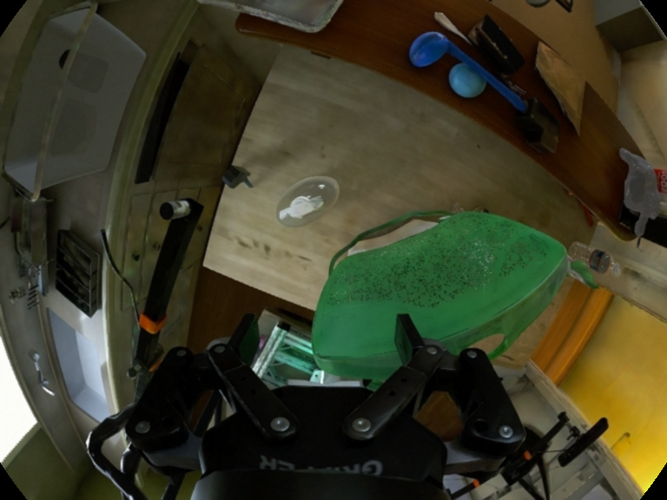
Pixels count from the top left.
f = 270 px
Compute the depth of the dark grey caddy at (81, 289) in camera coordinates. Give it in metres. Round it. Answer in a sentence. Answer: Looking through the camera, the dark grey caddy at (81, 289) is about 0.64 metres away.
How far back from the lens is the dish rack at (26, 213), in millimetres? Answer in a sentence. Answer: From where the picture was taken, the dish rack at (26, 213) is about 503 millimetres away.
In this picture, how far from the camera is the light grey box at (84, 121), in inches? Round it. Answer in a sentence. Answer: The light grey box at (84, 121) appears at a camera distance of 16 inches.
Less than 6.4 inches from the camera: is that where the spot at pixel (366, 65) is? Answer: no
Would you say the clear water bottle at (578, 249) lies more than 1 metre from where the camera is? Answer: no
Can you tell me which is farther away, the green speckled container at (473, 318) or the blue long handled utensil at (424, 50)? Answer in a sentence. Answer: For the green speckled container at (473, 318) versus the blue long handled utensil at (424, 50), the deeper object is the blue long handled utensil.
